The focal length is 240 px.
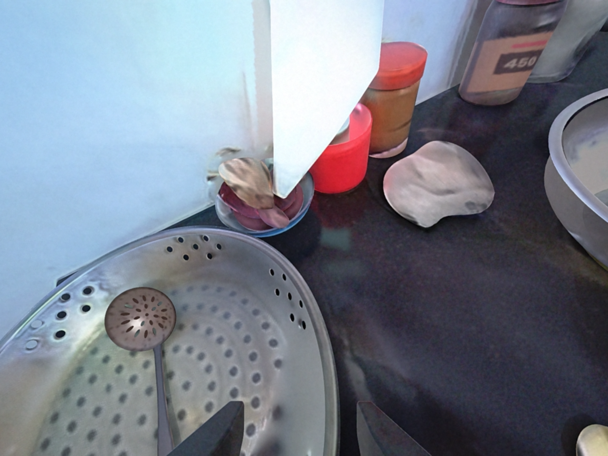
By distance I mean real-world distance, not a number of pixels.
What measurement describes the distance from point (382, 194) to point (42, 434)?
1.332 ft

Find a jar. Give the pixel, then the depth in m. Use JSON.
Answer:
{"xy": [495, 48], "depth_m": 0.318}

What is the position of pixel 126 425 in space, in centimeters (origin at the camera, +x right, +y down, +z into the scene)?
(-15.1, 16.8, 20.3)

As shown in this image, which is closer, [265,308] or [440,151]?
[265,308]

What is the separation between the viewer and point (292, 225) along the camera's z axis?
0.862 ft

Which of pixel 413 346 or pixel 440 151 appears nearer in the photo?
pixel 413 346

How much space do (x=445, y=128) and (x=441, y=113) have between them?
4.2cm

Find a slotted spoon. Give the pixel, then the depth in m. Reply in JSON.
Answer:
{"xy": [140, 296], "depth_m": 0.238}

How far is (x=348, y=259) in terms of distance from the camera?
26.1 centimetres

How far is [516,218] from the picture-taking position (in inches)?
10.12

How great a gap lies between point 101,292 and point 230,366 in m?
0.168

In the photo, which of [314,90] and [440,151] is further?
[440,151]

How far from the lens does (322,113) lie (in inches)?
8.18

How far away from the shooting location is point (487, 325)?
0.672 ft

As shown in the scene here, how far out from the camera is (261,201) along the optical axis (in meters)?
0.263

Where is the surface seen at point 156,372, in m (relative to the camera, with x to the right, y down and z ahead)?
(-0.134, 0.131, 0.218)

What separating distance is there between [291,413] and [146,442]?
123 mm

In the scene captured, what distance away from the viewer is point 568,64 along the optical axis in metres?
0.358

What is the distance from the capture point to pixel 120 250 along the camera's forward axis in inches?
10.21
